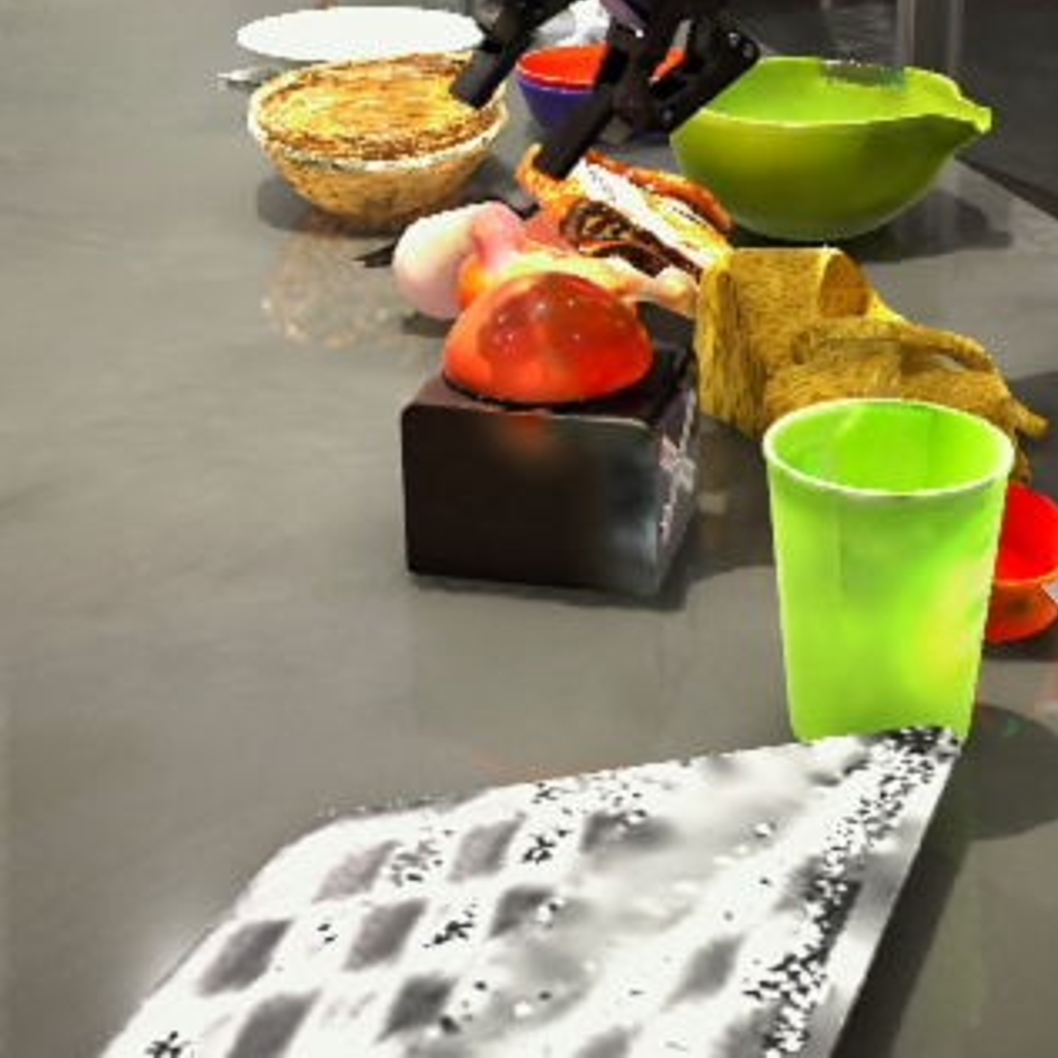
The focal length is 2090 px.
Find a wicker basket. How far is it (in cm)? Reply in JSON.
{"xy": [406, 115], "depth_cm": 153.2}
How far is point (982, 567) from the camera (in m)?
0.723
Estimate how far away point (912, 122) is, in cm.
127.3
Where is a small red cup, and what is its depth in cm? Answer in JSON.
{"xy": [1039, 594], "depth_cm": 81.7}
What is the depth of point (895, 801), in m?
0.672
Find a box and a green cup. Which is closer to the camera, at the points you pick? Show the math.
Box: at (500, 463), depth ≈ 86.3 cm
Green cup: at (919, 480), depth ≈ 77.7 cm
Depths: 77.7 < 86.3
Answer: green cup
